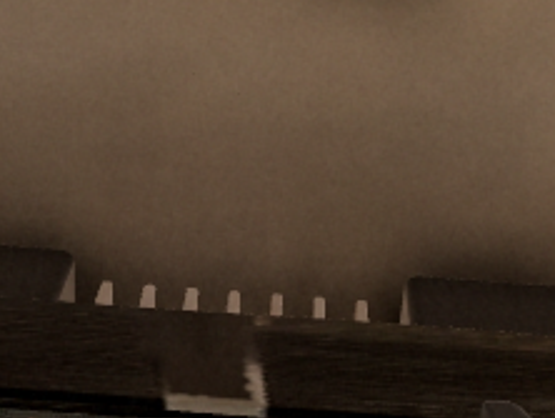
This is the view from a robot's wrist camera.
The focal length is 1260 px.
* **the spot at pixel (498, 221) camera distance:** 18.8 cm
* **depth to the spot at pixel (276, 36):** 17.7 cm
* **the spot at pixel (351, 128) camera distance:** 18.3 cm
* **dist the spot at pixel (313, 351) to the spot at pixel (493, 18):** 5.3 cm
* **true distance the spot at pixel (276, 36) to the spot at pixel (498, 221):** 4.4 cm
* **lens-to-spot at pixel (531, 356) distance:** 16.5 cm
